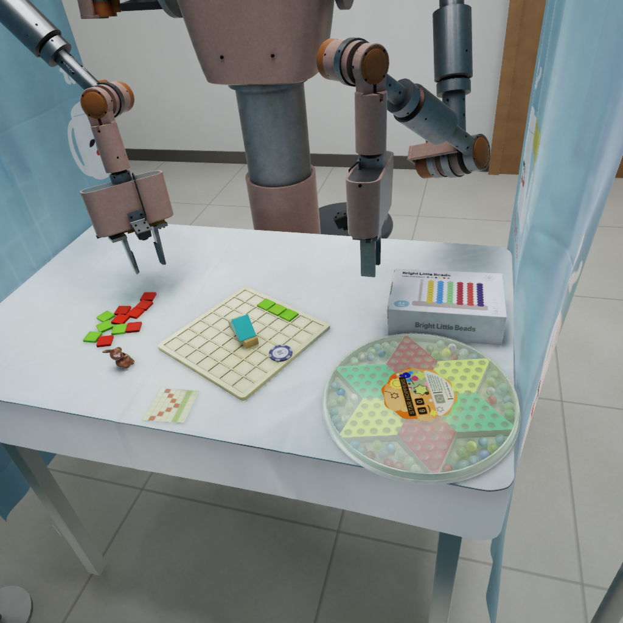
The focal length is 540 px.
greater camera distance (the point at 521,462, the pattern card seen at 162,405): point at 521,462
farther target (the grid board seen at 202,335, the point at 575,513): point at 575,513
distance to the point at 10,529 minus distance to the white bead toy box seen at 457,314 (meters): 0.66
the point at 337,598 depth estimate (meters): 1.30
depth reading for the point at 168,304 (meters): 1.05
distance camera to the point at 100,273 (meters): 1.17
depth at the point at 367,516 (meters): 1.46
